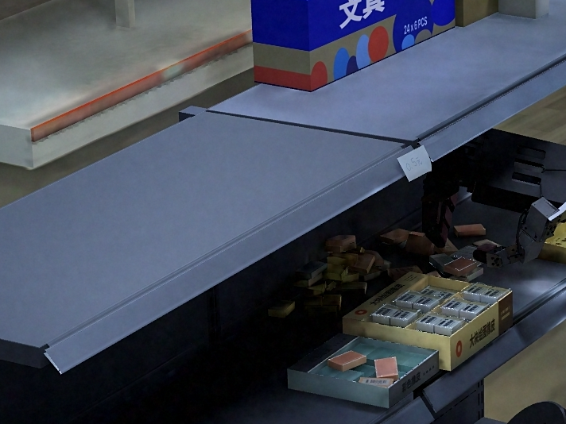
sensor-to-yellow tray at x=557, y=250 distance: 3.51 m
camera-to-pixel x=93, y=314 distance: 2.54 m
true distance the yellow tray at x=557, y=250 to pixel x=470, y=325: 0.36 m
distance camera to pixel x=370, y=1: 3.29 m
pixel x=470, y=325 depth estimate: 3.19 m
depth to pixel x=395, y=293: 3.29 m
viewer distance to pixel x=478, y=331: 3.22 m
